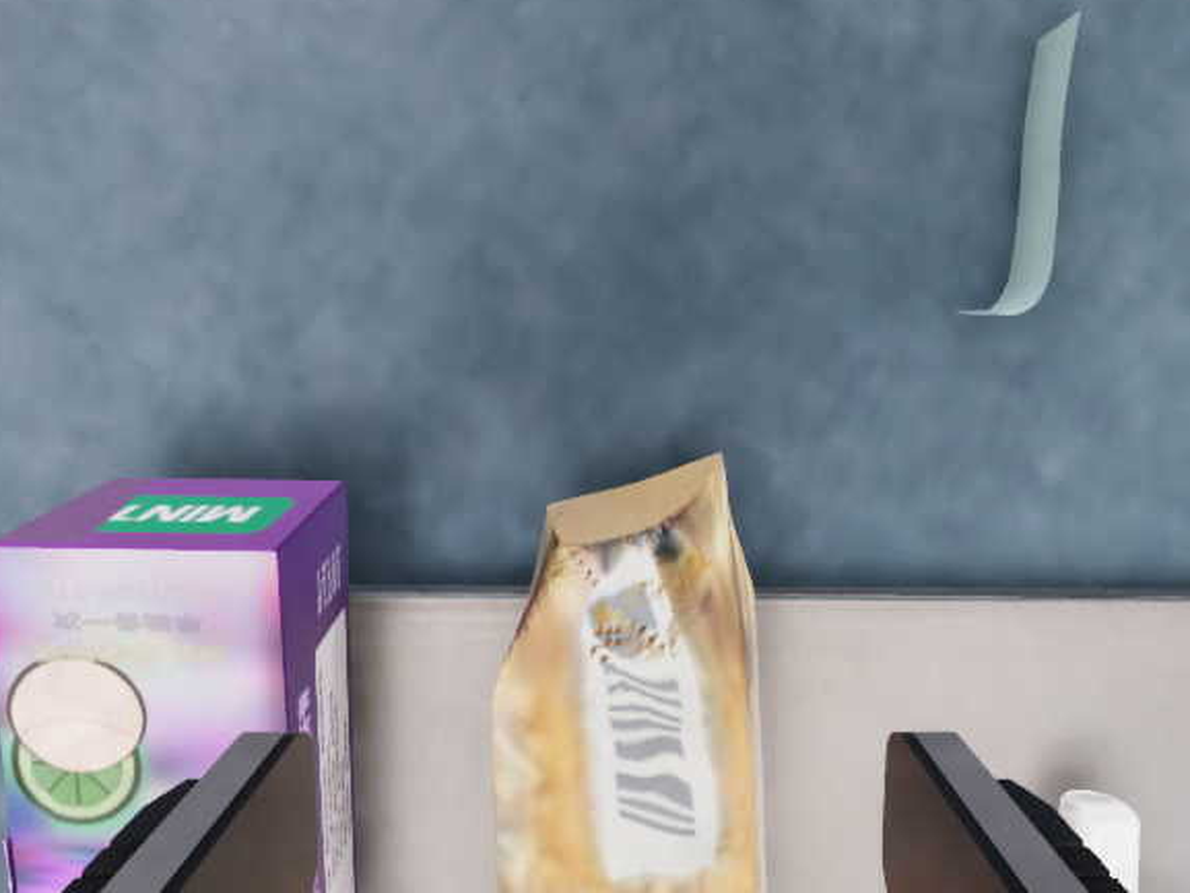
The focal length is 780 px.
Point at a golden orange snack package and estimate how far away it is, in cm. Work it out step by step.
Pixel: (675, 720)
Endpoints: (497, 678), (756, 671)
Span in the image = √((756 - 497)² + (678 - 671)²) = 259 px
Physical span ≈ 5.1 cm
Distance from the camera = focal length · physical span / span in the image = 780 · 5.1 / 259 = 15.4 cm
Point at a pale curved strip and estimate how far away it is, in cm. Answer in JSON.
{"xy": [1046, 110], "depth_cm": 17.6}
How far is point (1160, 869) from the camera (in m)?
0.191
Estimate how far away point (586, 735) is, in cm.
15.0
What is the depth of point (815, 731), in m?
0.188
